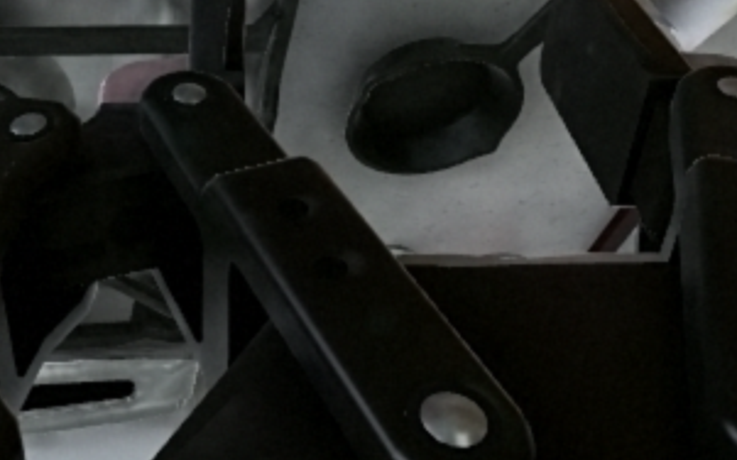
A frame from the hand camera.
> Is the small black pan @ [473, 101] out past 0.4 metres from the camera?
yes
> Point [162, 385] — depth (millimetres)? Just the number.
640
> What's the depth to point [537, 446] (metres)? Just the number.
0.09
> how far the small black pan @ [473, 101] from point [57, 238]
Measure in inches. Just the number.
18
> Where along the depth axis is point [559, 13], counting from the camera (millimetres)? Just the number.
166
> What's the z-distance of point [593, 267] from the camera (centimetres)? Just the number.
11
